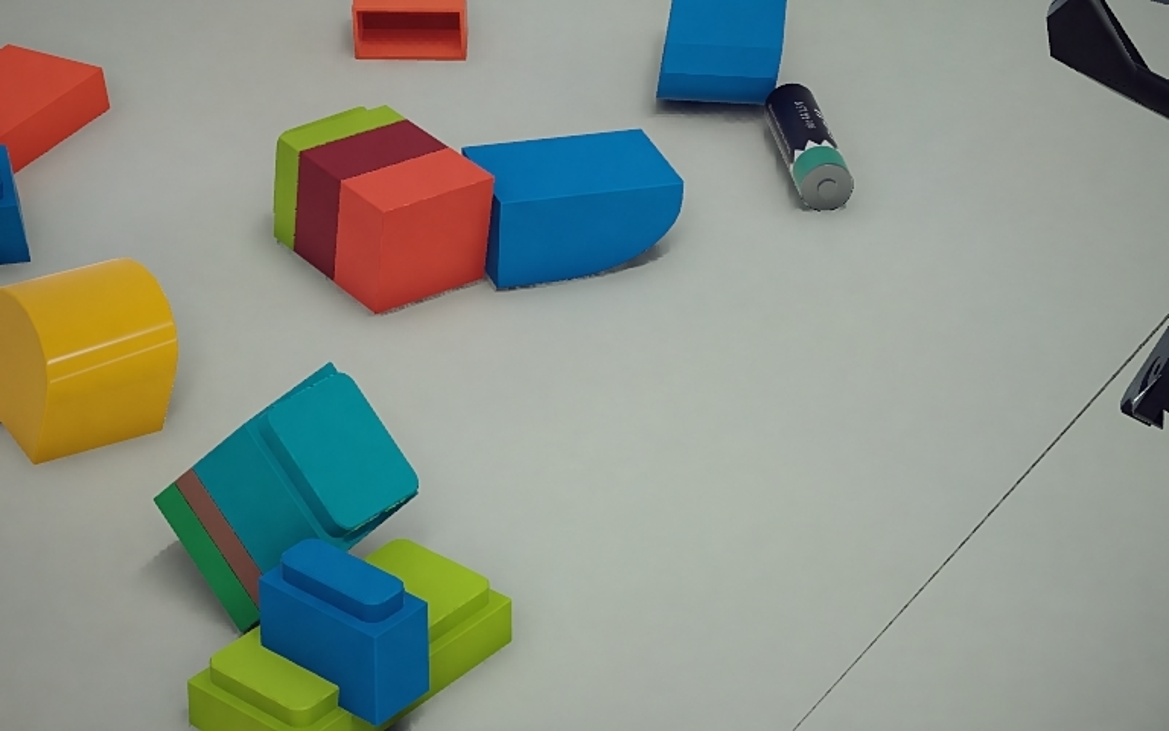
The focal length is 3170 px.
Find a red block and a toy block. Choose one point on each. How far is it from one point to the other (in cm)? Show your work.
Red block: at (410, 210), depth ≈ 75.9 cm
Toy block: at (340, 629), depth ≈ 61.8 cm
Gap in the image plane ≈ 8.9 cm
Depth gap = 75.9 - 61.8 = 14.1 cm
Total distance = √(gap in the image plane² + depth gap²) = √(8.9² + 14.1²) = 16.7 cm
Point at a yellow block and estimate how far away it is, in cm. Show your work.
Location: (73, 354)
Edges: (62, 271), (106, 445)
Span in pixels = √((106 - 62)² + (445 - 271)²) = 179 px
Actual span ≈ 4.4 cm
Distance from the camera = focal length · actual span / span in pixels = 3170 · 4.4 / 179 = 77.9 cm
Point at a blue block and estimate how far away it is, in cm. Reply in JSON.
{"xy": [551, 191], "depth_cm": 78.0}
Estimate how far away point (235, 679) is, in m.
0.62
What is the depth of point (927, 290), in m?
0.79
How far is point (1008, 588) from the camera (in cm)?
68.0
